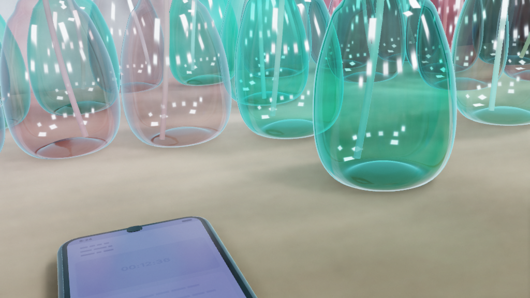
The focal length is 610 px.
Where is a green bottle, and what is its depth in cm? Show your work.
Location: (376, 64)
Opposite edges: (313, 95), (456, 95)
Span in the image = 456 - 313 = 143 px
Physical span ~ 8.2 cm
Depth = focal length * physical span / span in the image = 610 * 8.2 / 143 = 35.0 cm
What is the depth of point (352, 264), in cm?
28.4
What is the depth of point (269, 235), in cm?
31.9
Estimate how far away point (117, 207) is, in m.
0.368
